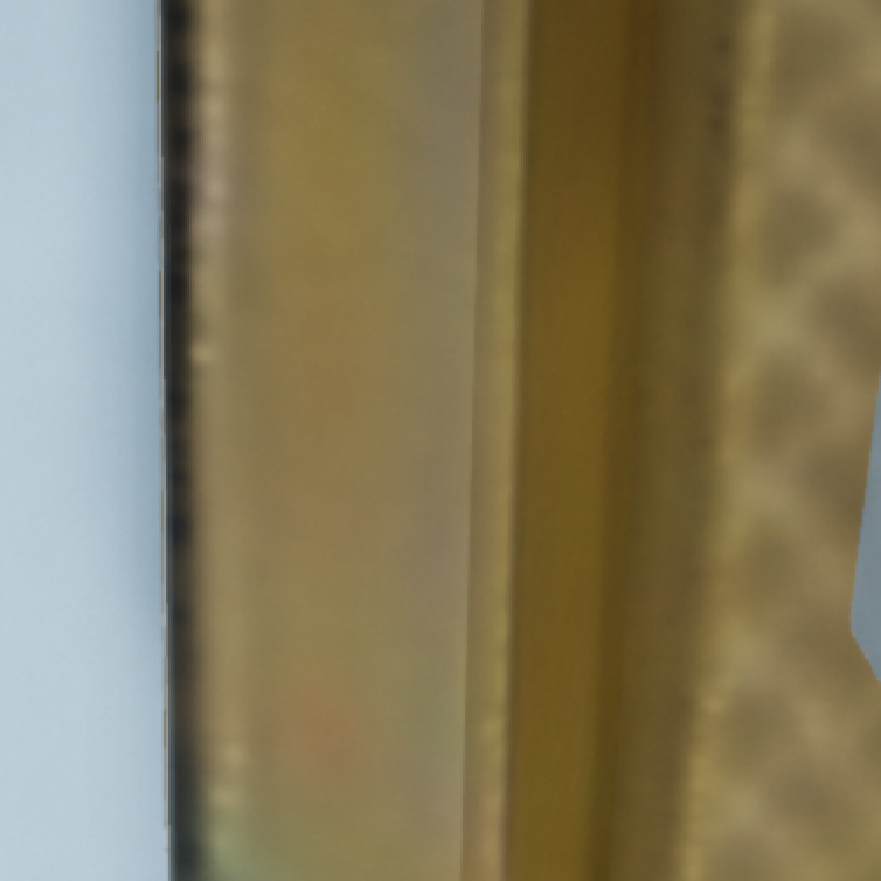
How far do the fingertips need to slide left or right to match up with pixel (515, 87)?
=> right 0.009 meters
After going 0.02 meters forward, am I still short of pixel (800, 753)? True or false?
=> true
In image space from the wrist cam, does the gripper go up or down toward pixel (800, 753)?
=> down
Estimate the left/right move needed to align the gripper with pixel (800, 753).
=> right 0.038 meters
How much does the wrist need to advance for the fingertips to be even with pixel (515, 87)?
=> 0.019 meters
